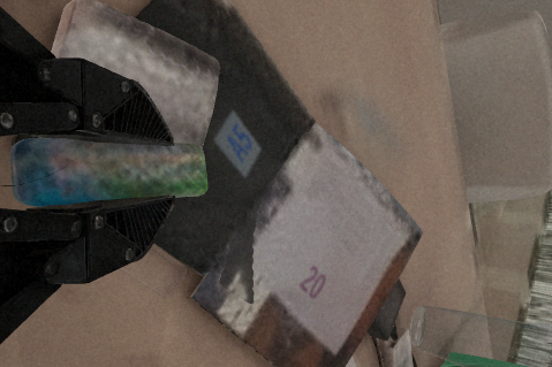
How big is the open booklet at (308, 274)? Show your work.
Real size ≈ 22.9 cm
Opposite edges: (254, 350), (376, 179)
Size in pixels = √((376 - 254)² + (350 - 179)²) = 210 px
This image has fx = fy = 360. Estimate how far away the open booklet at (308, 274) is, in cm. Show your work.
Depth = focal length · real size / size in pixels = 360 · 22.9 / 210 = 39.3 cm
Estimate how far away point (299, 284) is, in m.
0.363
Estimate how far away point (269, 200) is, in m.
0.338
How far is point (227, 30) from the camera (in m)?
0.302
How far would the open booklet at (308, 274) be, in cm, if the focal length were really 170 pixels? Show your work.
Depth = focal length · real size / size in pixels = 170 · 22.9 / 210 = 18.5 cm
